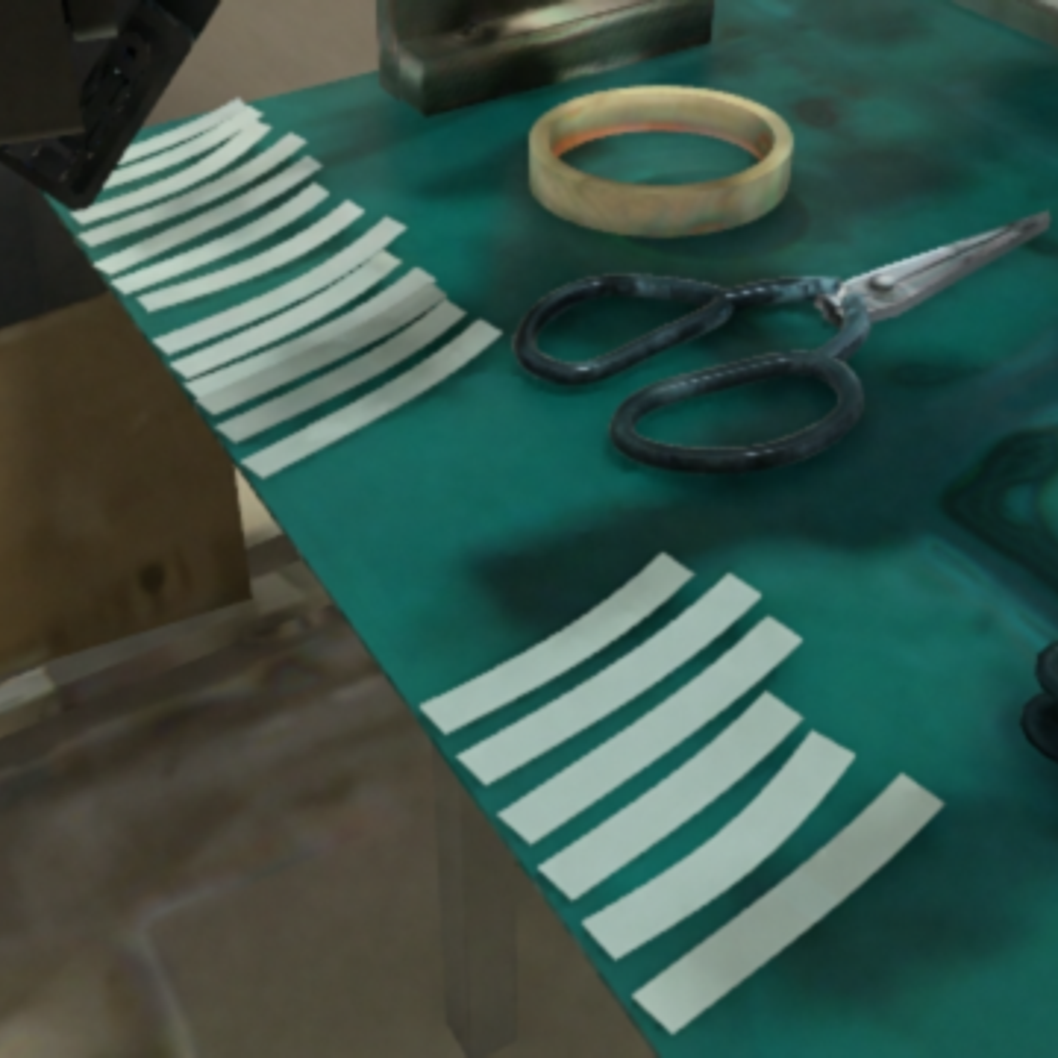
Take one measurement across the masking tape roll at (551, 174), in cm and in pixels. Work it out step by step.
True size ~ 10.0 cm
Edges: (529, 161), (790, 161)
Size in pixels = 790 - 529 = 261 px
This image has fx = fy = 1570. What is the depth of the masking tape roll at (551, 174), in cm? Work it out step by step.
Distance from the camera = focal length * true size / size in pixels = 1570 * 10.0 / 261 = 60.2 cm
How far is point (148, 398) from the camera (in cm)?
115.2
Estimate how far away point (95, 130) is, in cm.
36.5
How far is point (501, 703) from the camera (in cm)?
40.9
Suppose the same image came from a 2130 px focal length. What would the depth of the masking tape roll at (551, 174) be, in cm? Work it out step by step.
Distance from the camera = focal length * true size / size in pixels = 2130 * 10.0 / 261 = 81.6 cm
